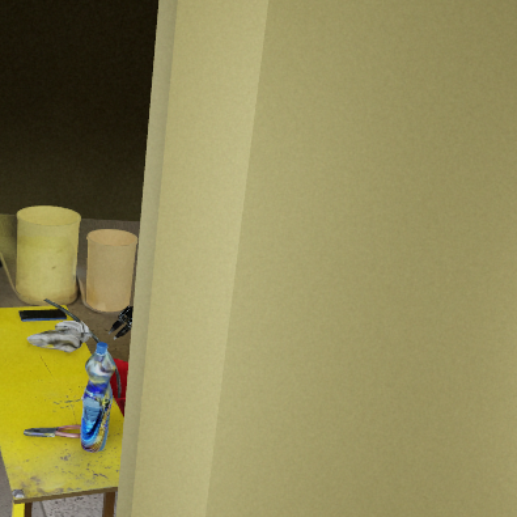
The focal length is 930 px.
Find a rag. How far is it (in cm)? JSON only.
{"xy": [71, 342], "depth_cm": 301.8}
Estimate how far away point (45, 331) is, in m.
3.069
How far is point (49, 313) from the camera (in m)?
3.253
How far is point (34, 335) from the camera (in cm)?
303.7
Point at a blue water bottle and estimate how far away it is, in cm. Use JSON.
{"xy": [100, 409], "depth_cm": 242.8}
